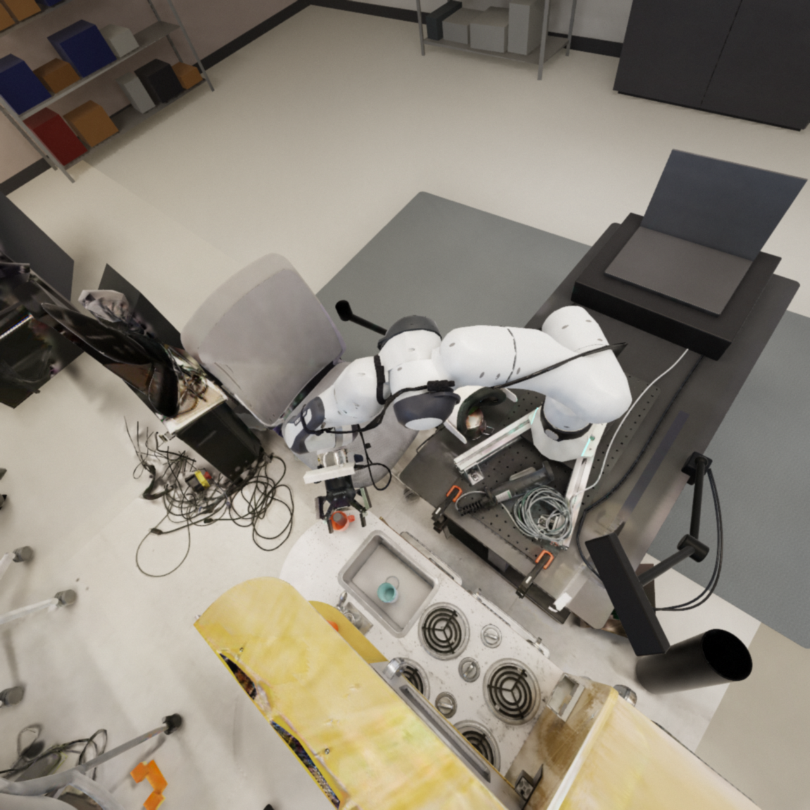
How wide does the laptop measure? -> 0.34 m
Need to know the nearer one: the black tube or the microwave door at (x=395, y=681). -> the microwave door
